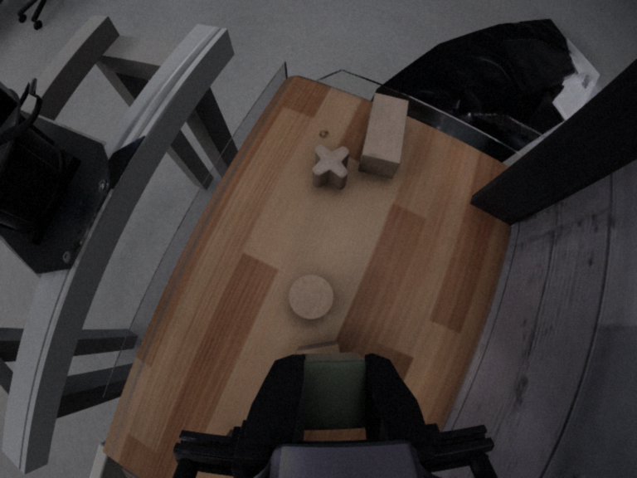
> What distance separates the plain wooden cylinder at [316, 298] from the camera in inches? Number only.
8.0
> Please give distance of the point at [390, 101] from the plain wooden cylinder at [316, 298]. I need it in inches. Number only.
6.3
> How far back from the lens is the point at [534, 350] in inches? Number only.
5.9
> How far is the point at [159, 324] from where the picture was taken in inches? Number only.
8.9
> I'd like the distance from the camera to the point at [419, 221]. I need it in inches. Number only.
9.6
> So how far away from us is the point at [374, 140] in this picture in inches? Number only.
9.0
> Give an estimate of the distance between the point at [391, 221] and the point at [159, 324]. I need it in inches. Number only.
7.7
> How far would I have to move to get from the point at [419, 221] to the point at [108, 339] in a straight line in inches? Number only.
27.4
